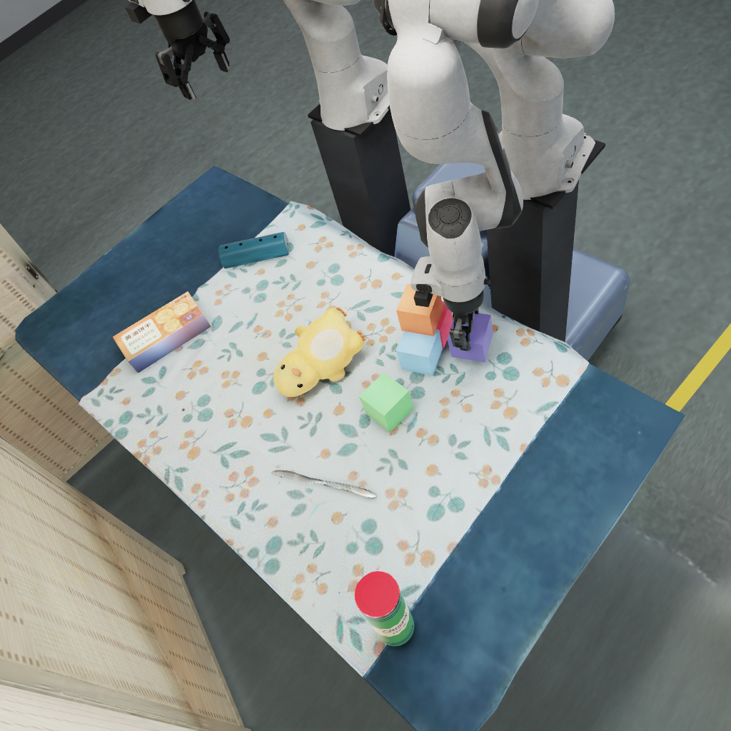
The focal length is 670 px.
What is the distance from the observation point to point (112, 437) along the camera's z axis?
2.291 m

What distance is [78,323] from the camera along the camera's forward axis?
5.524ft

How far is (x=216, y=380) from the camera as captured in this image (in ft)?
4.904

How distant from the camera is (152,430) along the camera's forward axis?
145.5cm

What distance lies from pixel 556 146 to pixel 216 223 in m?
0.927

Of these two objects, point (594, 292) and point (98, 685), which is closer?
point (98, 685)

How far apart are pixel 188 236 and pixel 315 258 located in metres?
0.388

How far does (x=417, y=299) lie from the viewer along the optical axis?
1.212m

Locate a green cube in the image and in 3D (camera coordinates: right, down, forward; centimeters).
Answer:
(392, 401), at (5.3, 7.0, 129.1)

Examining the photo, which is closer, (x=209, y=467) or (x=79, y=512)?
(x=209, y=467)

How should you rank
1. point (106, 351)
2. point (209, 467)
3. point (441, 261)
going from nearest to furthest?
1. point (441, 261)
2. point (209, 467)
3. point (106, 351)

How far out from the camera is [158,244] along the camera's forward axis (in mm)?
1787

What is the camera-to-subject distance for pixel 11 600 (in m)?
1.036

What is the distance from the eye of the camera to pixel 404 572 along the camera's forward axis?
1177 mm

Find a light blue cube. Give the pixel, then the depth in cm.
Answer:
[425, 360], 134.8 cm

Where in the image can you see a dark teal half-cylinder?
(270,245)

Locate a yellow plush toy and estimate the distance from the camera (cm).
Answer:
(306, 363), 137.2 cm

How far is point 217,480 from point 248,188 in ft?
2.859

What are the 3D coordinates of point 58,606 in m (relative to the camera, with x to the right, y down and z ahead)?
(-0.537, 0.421, 1.164)

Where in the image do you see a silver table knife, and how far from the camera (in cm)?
[335, 484], 129.1 cm

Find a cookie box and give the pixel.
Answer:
[161, 336]

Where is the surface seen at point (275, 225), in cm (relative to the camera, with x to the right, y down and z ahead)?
(-23.5, -36.3, 173.4)

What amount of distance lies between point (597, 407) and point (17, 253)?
147.4 centimetres
